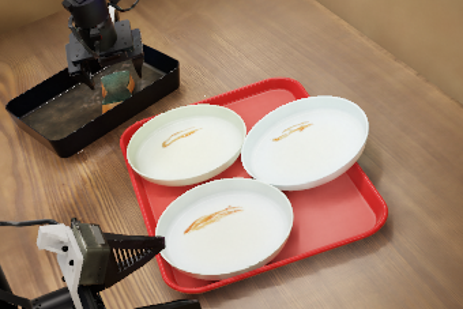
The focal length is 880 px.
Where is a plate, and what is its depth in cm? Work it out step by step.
Location: (203, 153)
Edge pixels: (130, 164), (244, 126)
Apparent span = √((244 - 130)² + (164 - 126)²) = 120 px
Physical span ≈ 18.3 cm
Depth = focal length × physical span / apparent span = 880 × 18.3 / 120 = 134.2 cm
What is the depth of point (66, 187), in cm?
135.7
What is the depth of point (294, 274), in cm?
109.2
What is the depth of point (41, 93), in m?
1.549
